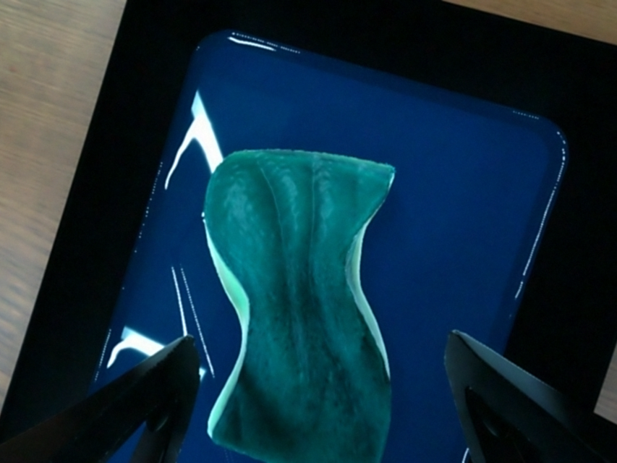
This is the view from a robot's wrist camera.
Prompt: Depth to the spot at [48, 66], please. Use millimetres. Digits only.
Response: 145

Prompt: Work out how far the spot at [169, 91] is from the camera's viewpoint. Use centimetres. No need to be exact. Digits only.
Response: 12

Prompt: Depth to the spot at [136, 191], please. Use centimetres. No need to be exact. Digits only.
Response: 12

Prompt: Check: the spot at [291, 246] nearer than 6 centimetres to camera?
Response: No

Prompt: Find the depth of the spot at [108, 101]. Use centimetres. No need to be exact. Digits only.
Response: 10

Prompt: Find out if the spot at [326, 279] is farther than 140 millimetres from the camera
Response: No

